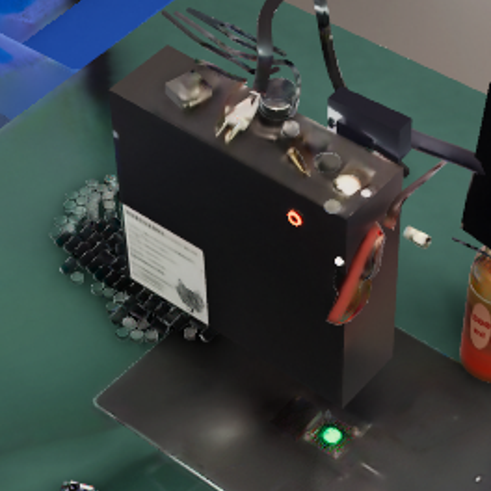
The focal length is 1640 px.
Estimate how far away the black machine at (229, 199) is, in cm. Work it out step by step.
Actual size ≈ 30.5 cm
Opposite edges: (111, 127), (396, 302)
Apparent size = √((396 − 111)² + (302 − 127)²) = 334 px
Distance = focal length × actual size / apparent size = 1640 × 30.5 / 334 = 149.8 cm
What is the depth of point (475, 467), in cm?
159.8
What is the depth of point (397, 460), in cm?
161.0
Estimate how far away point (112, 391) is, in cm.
169.2
